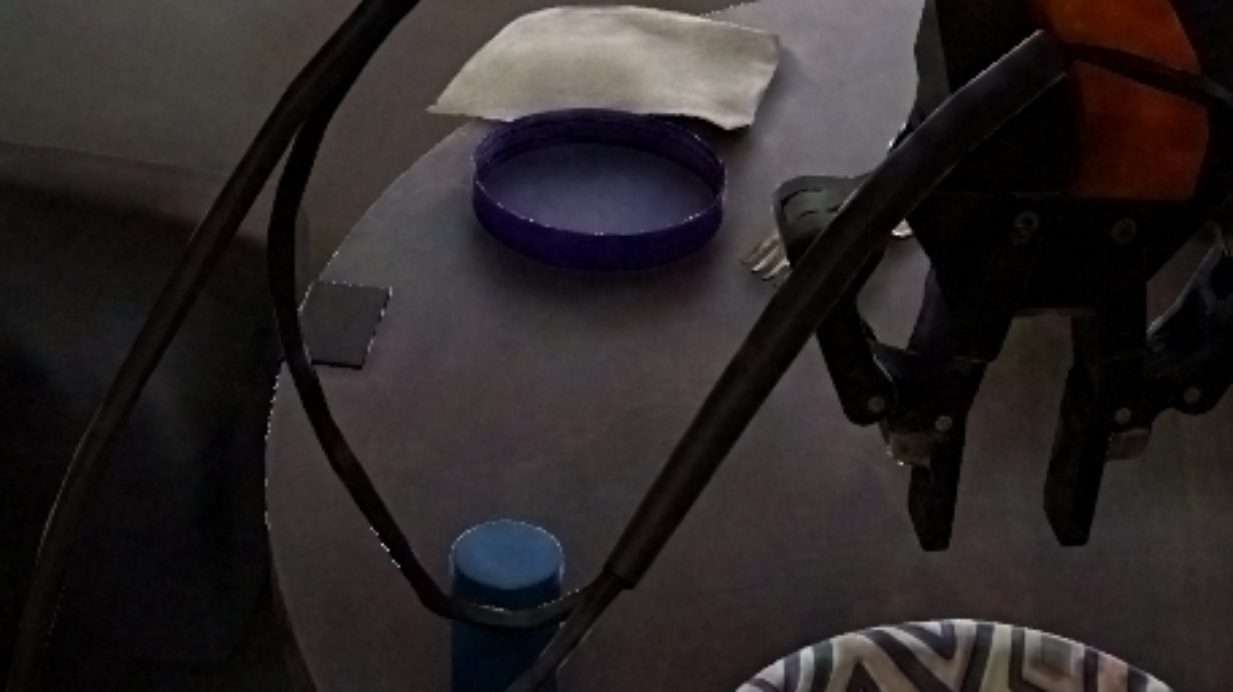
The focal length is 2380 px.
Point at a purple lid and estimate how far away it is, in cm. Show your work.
Position in the image: (582, 163)
Endpoints: (470, 189), (727, 189)
Apparent size = 727 − 470 = 257 px
True size ≈ 9.5 cm
Depth = focal length × true size / apparent size = 2380 × 9.5 / 257 = 88.0 cm
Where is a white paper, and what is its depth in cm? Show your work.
Position in the image: (550, 47)
Endpoints: (470, 59), (772, 73)
Apparent size = √((772 − 470)² + (73 − 59)²) = 302 px
True size ≈ 12.2 cm
Depth = focal length × true size / apparent size = 2380 × 12.2 / 302 = 96.1 cm
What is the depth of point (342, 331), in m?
0.80
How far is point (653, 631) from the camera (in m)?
0.69
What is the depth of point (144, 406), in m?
1.34
